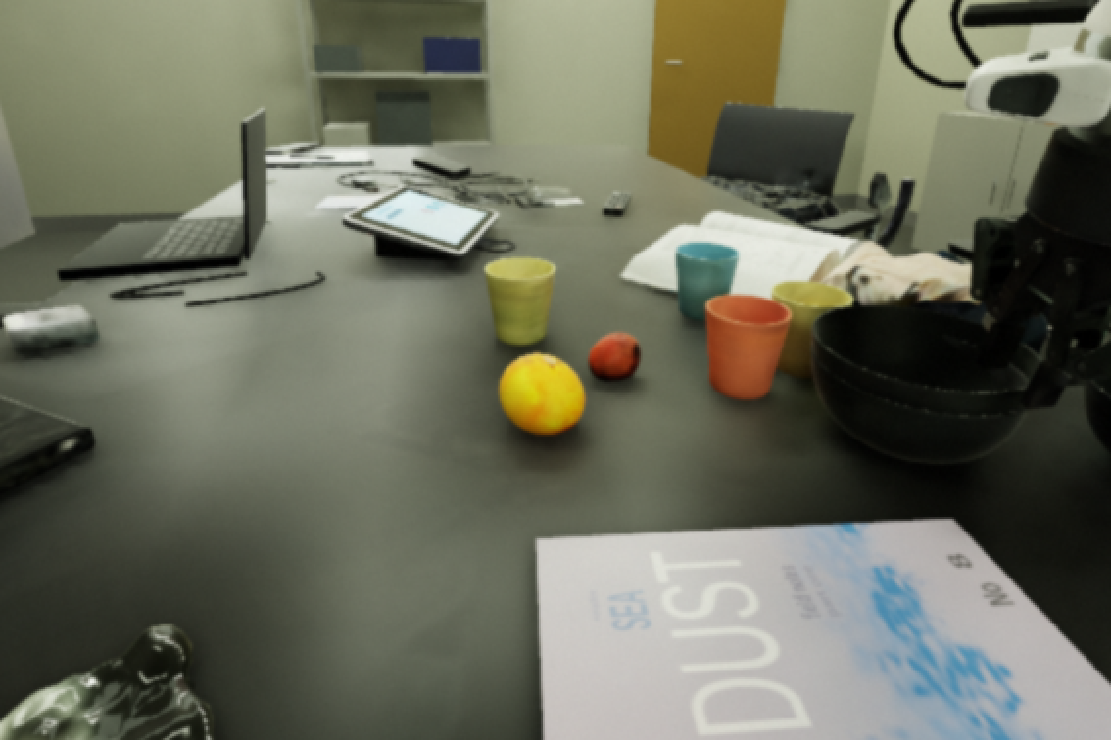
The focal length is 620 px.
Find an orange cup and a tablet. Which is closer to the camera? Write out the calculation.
Orange cup: at (731, 351), depth ≈ 56.8 cm
Tablet: at (402, 218), depth ≈ 99.5 cm
Comparison: 56.8 < 99.5
Closer: orange cup
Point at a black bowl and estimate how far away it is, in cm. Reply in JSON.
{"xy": [943, 382], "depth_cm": 56.5}
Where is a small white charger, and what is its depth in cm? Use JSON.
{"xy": [38, 323], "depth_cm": 66.2}
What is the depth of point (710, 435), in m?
0.53
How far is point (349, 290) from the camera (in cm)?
85.4
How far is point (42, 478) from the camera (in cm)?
46.8
